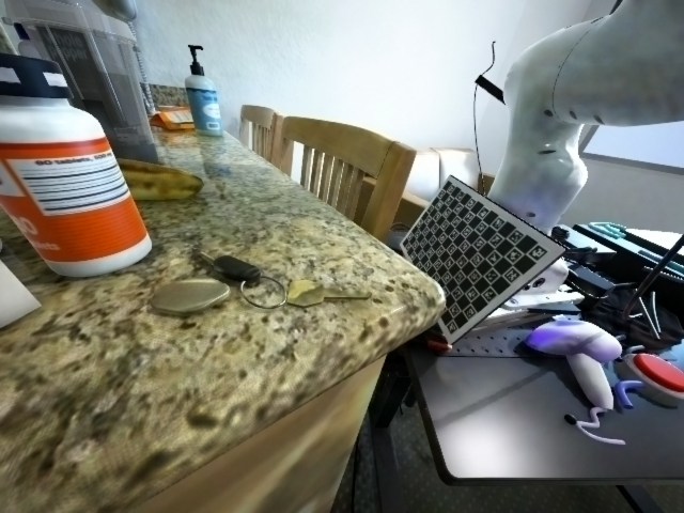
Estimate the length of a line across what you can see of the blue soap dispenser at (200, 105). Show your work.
Actual span ≈ 6.7 cm
Edges: (190, 108), (217, 103)
Span in the image = √((217 - 190)² + (108 - 103)²) = 27 px
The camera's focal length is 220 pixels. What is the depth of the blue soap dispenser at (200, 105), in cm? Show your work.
Depth = focal length × actual span / span in the image = 220 × 6.7 / 27 = 54.6 cm
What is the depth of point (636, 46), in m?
0.214
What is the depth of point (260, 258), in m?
0.170
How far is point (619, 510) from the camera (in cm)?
78.1
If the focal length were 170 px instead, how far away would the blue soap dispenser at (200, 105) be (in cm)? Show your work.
Depth = focal length × actual span / span in the image = 170 × 6.7 / 27 = 42.2 cm
